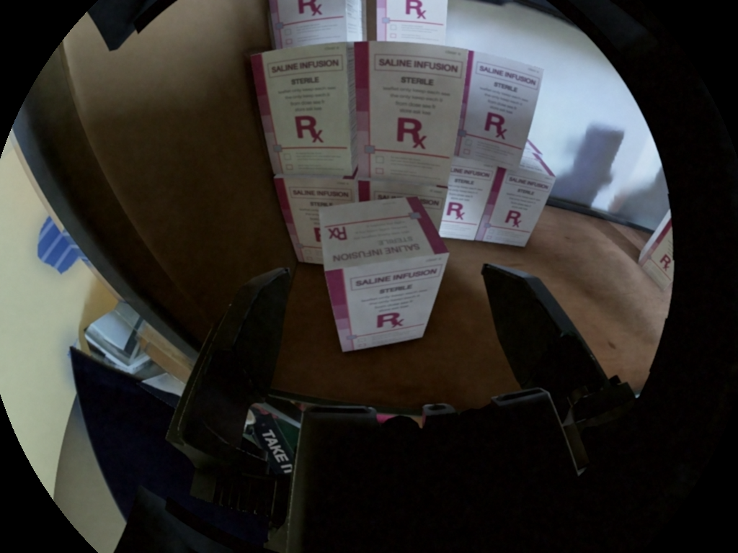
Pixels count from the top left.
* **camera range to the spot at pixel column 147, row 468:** 0.251m
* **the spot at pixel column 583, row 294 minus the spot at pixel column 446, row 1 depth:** 0.102m
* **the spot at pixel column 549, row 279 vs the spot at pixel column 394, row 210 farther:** the spot at pixel column 549, row 279
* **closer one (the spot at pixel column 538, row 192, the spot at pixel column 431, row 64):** the spot at pixel column 431, row 64
